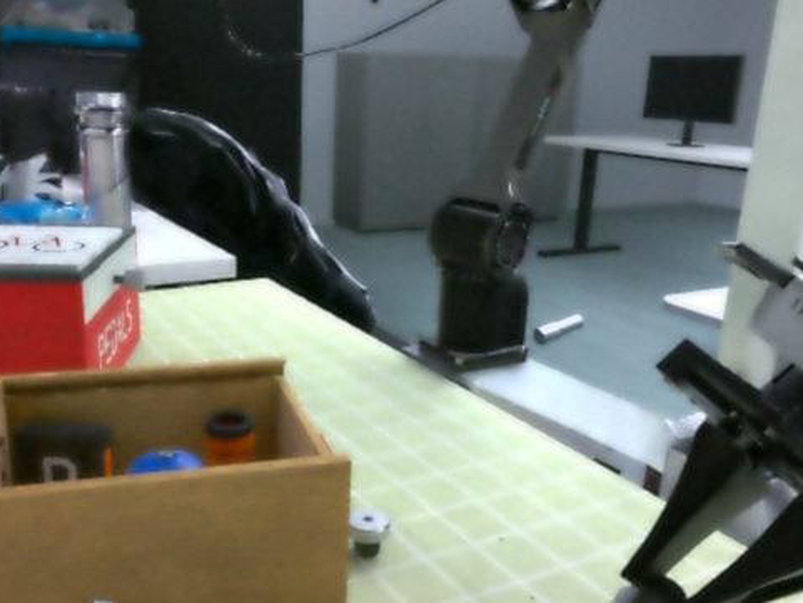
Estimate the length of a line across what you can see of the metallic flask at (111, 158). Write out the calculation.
Actual size ≈ 7.9 cm
Opposite edges: (80, 159), (128, 158)
Size in the image = √((128 - 80)² + (159 - 158)²) = 48 px
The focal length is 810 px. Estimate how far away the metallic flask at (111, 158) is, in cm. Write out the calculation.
Depth = focal length · actual size / size in the image = 810 · 7.9 / 48 = 133.3 cm
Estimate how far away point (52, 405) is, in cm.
50.5
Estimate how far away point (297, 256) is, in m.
1.876
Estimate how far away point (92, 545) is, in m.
0.377
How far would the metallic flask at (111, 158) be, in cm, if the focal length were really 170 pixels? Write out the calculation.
Depth = focal length · actual size / size in the image = 170 · 7.9 / 48 = 28.0 cm
